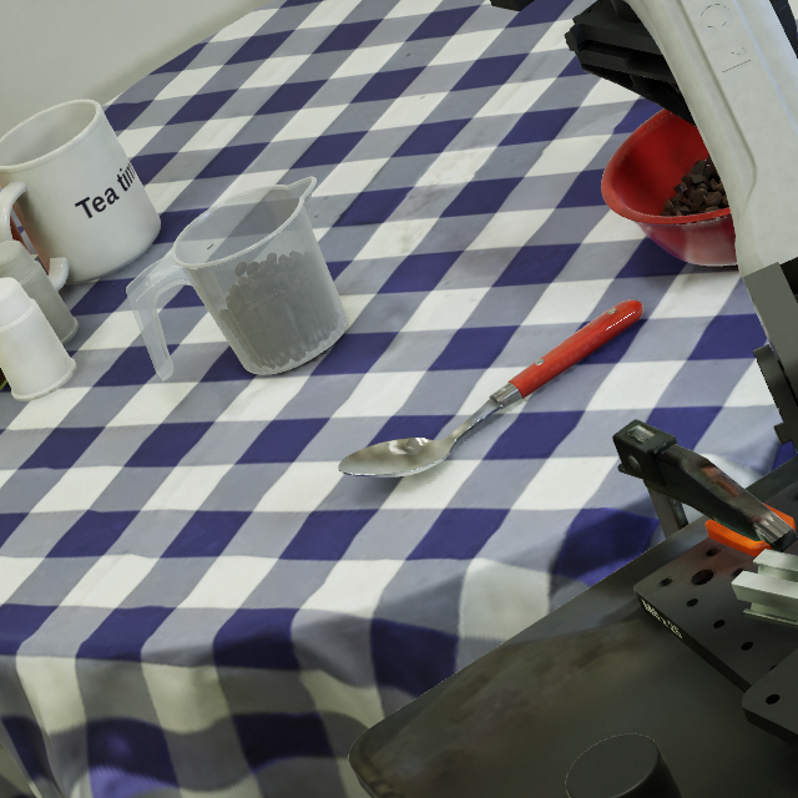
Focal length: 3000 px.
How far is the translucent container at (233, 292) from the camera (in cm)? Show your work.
True span ≈ 10.3 cm
Edges: (214, 205), (251, 372)
Span in the image = √((251 - 214)² + (372 - 205)²) = 171 px
Depth = focal length · true span / span in the image = 3000 · 10.3 / 171 = 180.7 cm
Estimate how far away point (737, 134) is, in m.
1.200
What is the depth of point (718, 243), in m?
1.602
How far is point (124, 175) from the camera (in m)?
1.974
